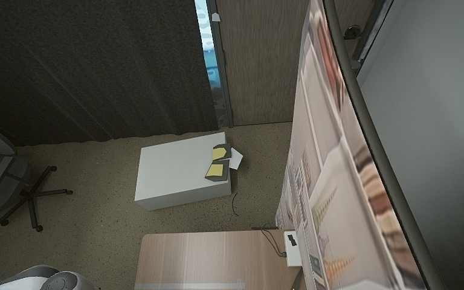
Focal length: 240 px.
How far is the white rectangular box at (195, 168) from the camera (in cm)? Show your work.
True span ≈ 86.7 cm
Endpoints: (137, 180), (241, 160)
Apparent span = √((241 − 137)² + (180 − 160)²) = 106 px
Depth = focal length × true span ÷ apparent span = 240 × 86.7 ÷ 106 = 196.3 cm
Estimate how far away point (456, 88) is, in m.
1.135
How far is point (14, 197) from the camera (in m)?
1.844
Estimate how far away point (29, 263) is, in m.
2.020
